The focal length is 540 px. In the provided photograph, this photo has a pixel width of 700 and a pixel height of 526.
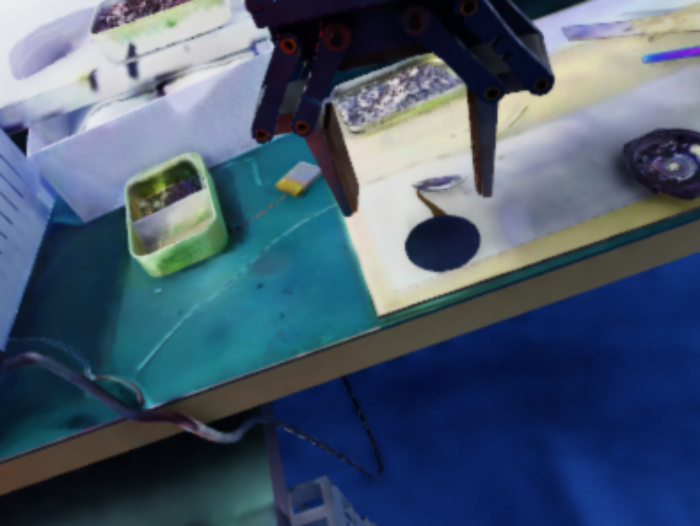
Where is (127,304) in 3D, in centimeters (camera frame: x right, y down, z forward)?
(-14.3, 2.8, 34.8)

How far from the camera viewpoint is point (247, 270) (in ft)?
1.118

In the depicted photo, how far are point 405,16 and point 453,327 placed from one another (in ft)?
0.558

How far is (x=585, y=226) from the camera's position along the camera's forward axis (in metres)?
0.292

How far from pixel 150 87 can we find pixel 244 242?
14.8 cm

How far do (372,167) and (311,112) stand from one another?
148 mm

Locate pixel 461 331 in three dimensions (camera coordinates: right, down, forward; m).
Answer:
(0.065, 0.041, 0.308)

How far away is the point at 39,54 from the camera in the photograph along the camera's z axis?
422 mm

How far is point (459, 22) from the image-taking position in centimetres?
19.9

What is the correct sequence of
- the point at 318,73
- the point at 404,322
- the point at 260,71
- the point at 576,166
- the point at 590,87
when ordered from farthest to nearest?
the point at 260,71
the point at 590,87
the point at 576,166
the point at 404,322
the point at 318,73

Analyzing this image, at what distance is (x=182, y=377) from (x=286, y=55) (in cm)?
18.2

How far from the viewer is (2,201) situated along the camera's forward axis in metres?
0.372

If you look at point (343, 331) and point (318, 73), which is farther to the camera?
point (343, 331)

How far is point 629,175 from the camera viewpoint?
0.308 m

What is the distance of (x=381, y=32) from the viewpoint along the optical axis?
8.00 inches

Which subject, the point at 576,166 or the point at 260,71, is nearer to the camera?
the point at 576,166

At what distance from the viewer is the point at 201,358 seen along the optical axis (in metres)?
0.304
